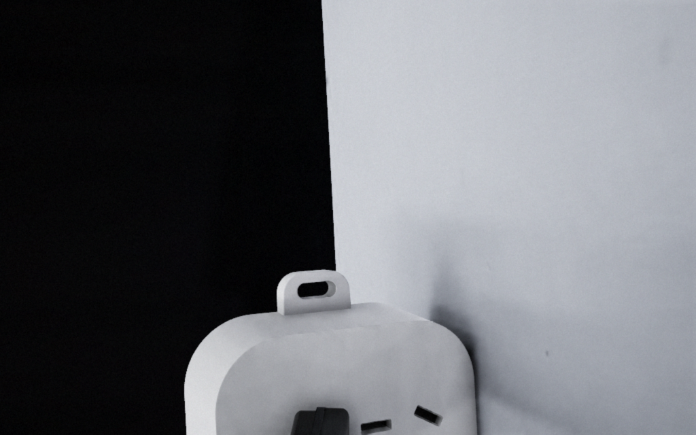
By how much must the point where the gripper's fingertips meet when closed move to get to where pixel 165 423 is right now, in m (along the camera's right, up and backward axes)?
(-0.293, -0.284, -1.016)

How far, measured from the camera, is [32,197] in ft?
3.788

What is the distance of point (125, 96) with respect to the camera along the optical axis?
1.189 meters

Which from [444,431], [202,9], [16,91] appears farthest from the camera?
[202,9]

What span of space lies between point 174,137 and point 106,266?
24.9 centimetres

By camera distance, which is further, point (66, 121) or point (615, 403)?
point (66, 121)

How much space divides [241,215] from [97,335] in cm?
30.2

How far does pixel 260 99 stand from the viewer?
1.267 m

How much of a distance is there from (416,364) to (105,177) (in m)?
1.107

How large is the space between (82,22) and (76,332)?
49.5cm

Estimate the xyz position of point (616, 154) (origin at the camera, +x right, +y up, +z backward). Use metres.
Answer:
(0.048, 0.011, -0.129)

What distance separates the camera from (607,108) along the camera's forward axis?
13.1 centimetres

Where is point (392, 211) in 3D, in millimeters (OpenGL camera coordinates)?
(14, 2, -233)

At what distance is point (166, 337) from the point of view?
3.864 feet

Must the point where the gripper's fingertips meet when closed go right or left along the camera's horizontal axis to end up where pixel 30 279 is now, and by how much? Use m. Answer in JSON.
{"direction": "left", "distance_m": 0.504}

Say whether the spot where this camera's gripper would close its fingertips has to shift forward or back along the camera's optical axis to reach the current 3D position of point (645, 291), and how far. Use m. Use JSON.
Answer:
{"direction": "back", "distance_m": 0.039}

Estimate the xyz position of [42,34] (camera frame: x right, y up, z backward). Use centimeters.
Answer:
(-49.2, 29.5, -115.8)

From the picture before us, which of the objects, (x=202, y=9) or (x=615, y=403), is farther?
(x=202, y=9)

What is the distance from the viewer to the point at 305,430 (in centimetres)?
14.9

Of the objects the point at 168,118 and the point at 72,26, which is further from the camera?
the point at 168,118

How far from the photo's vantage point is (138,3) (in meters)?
1.170

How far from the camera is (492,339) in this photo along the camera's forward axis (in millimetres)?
175

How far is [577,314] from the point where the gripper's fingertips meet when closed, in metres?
0.065

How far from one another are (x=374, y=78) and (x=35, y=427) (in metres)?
1.103

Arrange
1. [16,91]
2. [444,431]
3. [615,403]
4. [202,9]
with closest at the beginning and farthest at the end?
[615,403] → [444,431] → [16,91] → [202,9]

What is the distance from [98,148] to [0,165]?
0.154 meters

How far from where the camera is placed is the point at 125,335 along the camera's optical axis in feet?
3.816
